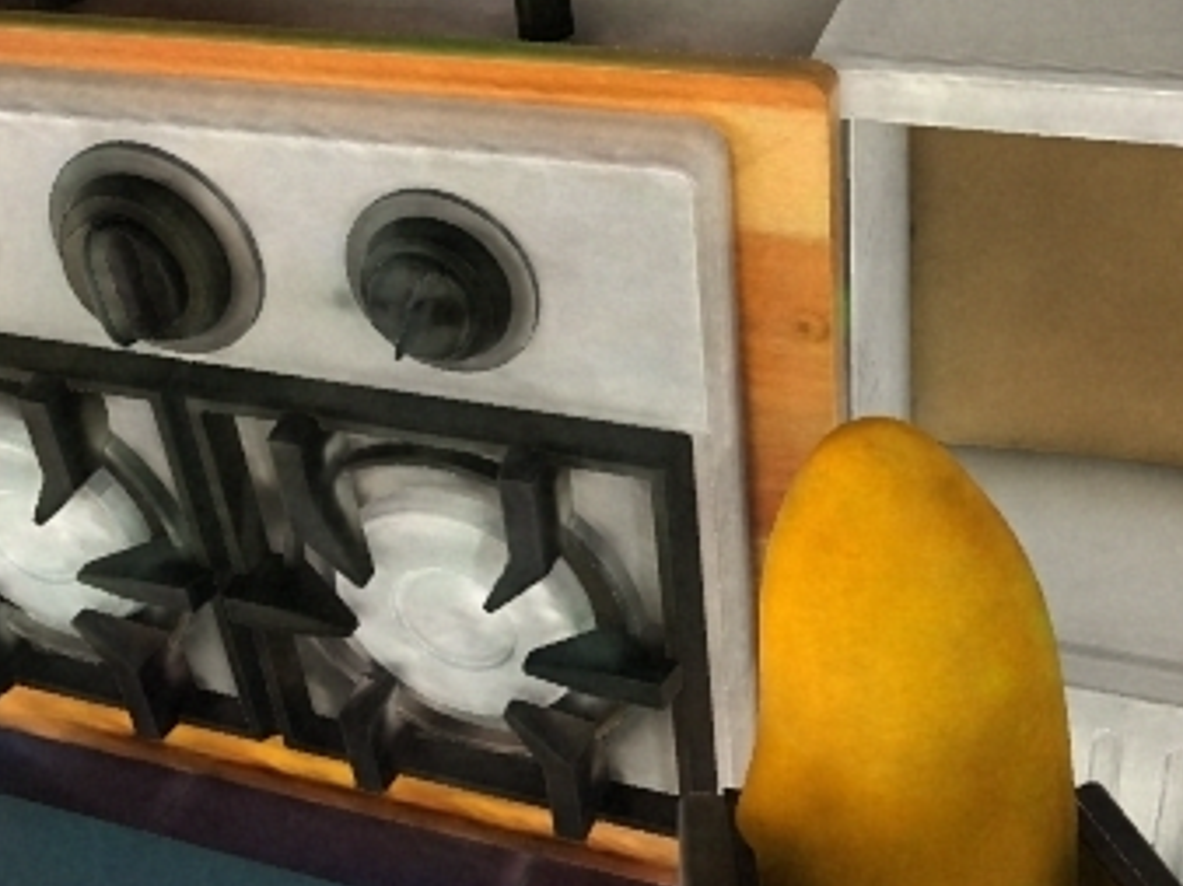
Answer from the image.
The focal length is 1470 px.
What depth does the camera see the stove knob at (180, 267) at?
357mm
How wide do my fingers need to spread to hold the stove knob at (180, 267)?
46mm
